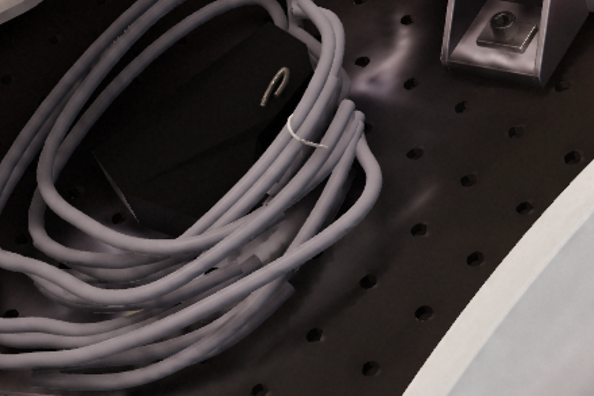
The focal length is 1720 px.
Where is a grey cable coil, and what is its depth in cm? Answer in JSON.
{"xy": [290, 87], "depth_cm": 59.0}
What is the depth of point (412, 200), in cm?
57.2
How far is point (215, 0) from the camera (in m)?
0.669
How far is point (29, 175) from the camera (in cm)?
62.4
